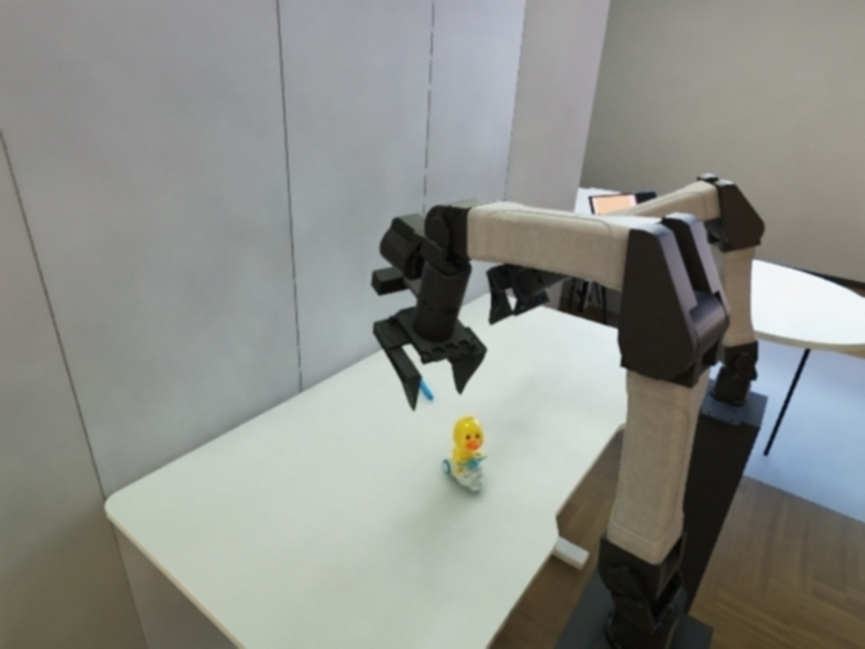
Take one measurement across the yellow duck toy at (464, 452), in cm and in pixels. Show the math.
Actual span: about 11.5 cm
Opposite edges: (462, 483), (468, 416)
Apparent span = sqrt((468 - 462)^2 + (483 - 416)^2) = 67 px
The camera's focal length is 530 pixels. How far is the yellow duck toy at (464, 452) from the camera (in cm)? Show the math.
Depth = focal length * actual span / apparent span = 530 * 11.5 / 67 = 91.0 cm
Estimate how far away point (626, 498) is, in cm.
51.8
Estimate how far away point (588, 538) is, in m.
1.77
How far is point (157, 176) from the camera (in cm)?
75.1
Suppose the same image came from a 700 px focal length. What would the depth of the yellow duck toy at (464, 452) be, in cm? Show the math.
Depth = focal length * actual span / apparent span = 700 * 11.5 / 67 = 120.1 cm
